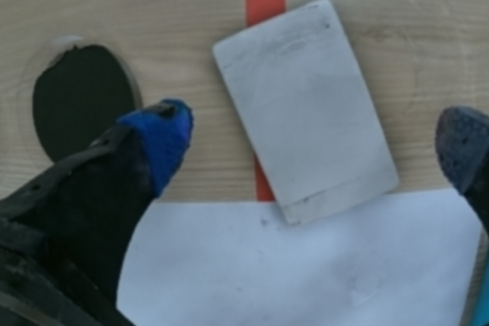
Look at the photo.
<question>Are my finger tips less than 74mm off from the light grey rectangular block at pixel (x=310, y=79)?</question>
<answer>Yes.</answer>
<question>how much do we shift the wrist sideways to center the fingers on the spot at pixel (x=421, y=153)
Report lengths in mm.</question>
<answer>Right: 64mm.</answer>
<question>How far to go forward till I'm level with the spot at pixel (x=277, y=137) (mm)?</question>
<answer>19mm.</answer>
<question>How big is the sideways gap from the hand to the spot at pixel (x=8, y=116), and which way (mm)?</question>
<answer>Left: 200mm.</answer>
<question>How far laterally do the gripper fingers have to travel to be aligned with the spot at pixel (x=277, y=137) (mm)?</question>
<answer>Left: 15mm.</answer>
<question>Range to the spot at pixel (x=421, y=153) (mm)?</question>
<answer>169mm.</answer>
